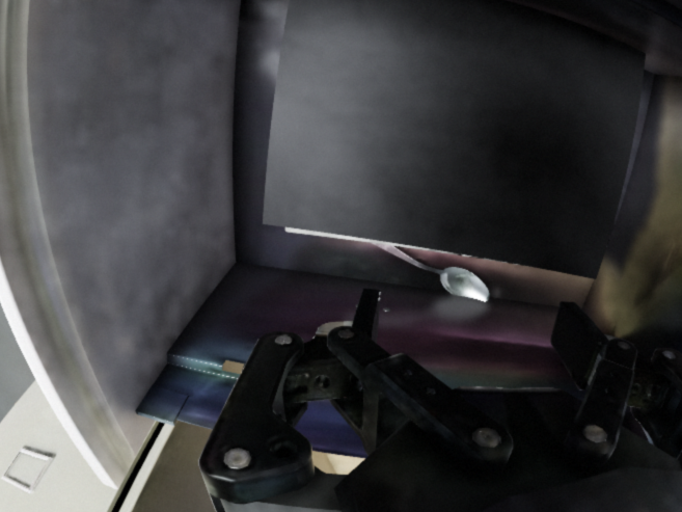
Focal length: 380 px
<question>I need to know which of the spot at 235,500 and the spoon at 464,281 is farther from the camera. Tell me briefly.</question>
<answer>I'd go with the spoon at 464,281.</answer>
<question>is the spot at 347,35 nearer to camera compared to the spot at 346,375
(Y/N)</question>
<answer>N</answer>
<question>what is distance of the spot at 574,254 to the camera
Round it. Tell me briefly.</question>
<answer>About 27 centimeters from the camera.</answer>
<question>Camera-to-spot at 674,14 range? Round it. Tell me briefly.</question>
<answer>It's roughly 12 centimeters from the lens.</answer>
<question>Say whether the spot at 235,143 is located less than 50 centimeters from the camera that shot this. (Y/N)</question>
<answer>Y</answer>
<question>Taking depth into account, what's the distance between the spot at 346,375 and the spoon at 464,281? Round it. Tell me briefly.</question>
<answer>~32 centimeters</answer>
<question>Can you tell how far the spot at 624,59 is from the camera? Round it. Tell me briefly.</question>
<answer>Estimated at 21 centimeters.</answer>
